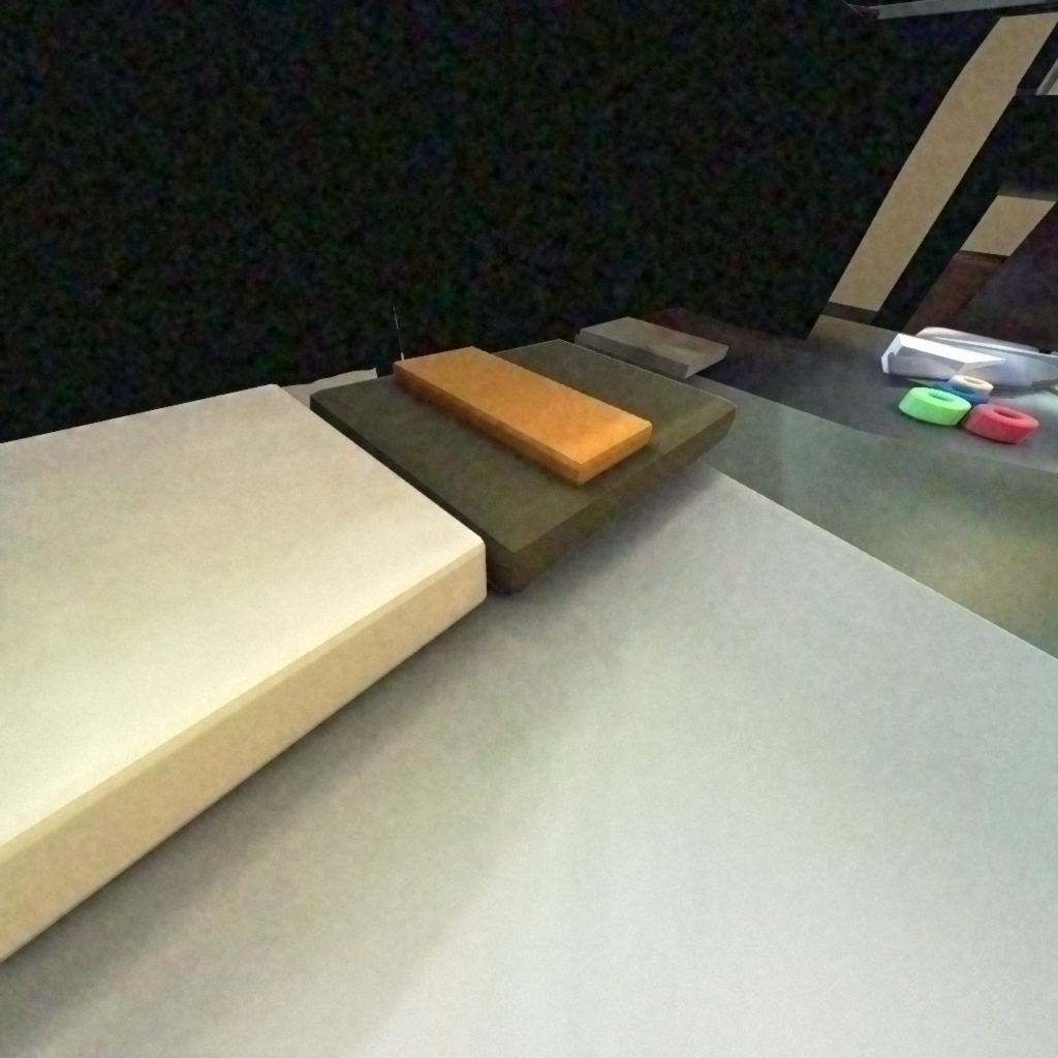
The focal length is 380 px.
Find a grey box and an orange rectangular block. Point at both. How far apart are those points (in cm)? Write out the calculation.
Grey box: pixel (641, 340), depth ≈ 34.7 cm
Orange rectangular block: pixel (510, 402), depth ≈ 16.5 cm
Gap in the image plane ≈ 16.2 cm
Depth gap = 34.7 − 16.5 = 18.2 cm
Distance = √(gap in the image plane² + depth gap²) = √(16.2² + 18.2²) = 24.4 cm
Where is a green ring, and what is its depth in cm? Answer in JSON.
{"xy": [942, 413], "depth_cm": 27.9}
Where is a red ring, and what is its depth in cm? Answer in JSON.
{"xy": [1000, 429], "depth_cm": 26.6}
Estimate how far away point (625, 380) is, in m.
0.233
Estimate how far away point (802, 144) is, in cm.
36.5
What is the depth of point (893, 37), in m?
0.306
